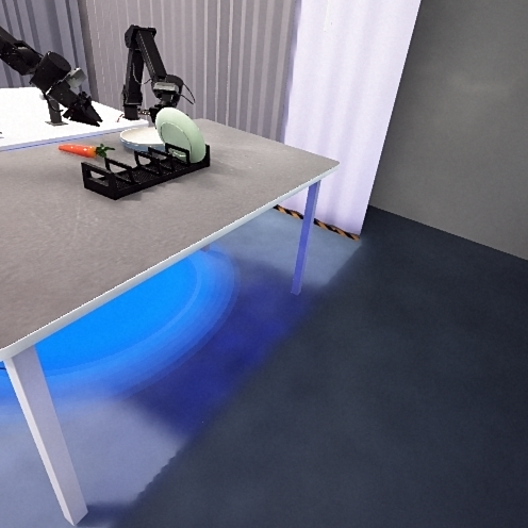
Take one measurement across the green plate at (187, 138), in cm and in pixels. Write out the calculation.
Actual size ~ 18.5 cm
Edges: (156, 118), (205, 149)
Size in the image = sqrt((205 - 156)**2 + (149 - 118)**2) = 58 px
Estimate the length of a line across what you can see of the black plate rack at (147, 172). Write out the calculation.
Actual size ~ 42.0 cm
Edges: (84, 184), (209, 155)
Size in the image = sqrt((209 - 84)**2 + (184 - 155)**2) = 128 px
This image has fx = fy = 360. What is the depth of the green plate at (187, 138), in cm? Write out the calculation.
Distance from the camera = focal length * actual size / size in the image = 360 * 18.5 / 58 = 114.8 cm
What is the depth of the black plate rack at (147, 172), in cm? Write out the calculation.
Distance from the camera = focal length * actual size / size in the image = 360 * 42.0 / 128 = 118.1 cm
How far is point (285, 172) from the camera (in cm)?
140.3
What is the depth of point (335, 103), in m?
2.319
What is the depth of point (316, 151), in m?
2.496
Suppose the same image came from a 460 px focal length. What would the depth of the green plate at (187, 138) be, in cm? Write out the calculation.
Distance from the camera = focal length * actual size / size in the image = 460 * 18.5 / 58 = 146.7 cm
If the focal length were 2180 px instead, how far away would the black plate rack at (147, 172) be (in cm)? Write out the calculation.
Distance from the camera = focal length * actual size / size in the image = 2180 * 42.0 / 128 = 715.3 cm
